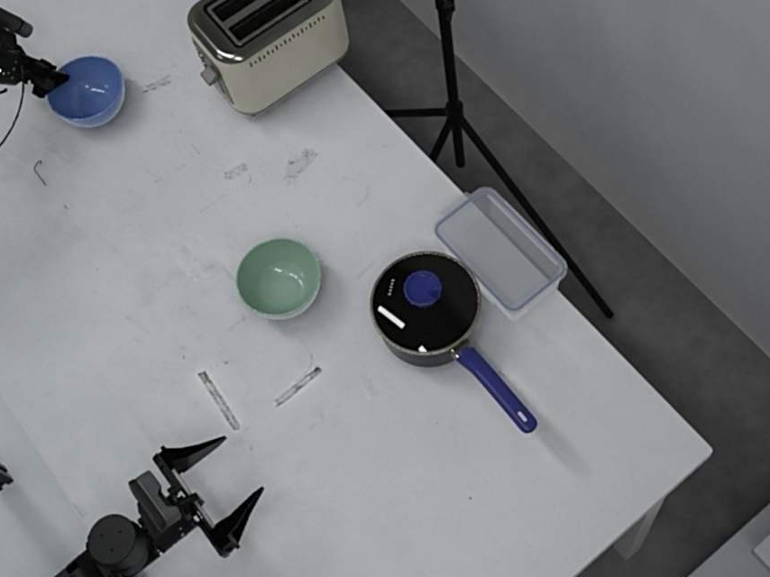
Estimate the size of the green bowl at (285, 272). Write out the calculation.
Real size ~ 13.3 cm
Edges: (259, 315), (297, 240)
Apparent size = sqrt((297 - 259)**2 + (315 - 240)**2) = 84 px
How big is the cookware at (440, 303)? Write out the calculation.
Real size ~ 16.3 cm
Edges: (369, 303), (481, 303)
Apparent size = 481 - 369 = 112 px
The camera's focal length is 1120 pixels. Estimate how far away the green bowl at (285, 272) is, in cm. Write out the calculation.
Distance from the camera = focal length * real size / apparent size = 1120 * 13.3 / 84 = 177.3 cm
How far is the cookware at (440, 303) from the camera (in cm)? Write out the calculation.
Distance from the camera = focal length * real size / apparent size = 1120 * 16.3 / 112 = 163.0 cm
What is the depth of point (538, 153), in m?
2.666
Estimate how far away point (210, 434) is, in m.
1.652
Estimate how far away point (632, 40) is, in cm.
202.5
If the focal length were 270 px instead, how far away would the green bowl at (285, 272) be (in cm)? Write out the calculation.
Distance from the camera = focal length * real size / apparent size = 270 * 13.3 / 84 = 42.8 cm
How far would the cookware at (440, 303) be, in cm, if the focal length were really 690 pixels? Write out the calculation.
Distance from the camera = focal length * real size / apparent size = 690 * 16.3 / 112 = 100.4 cm
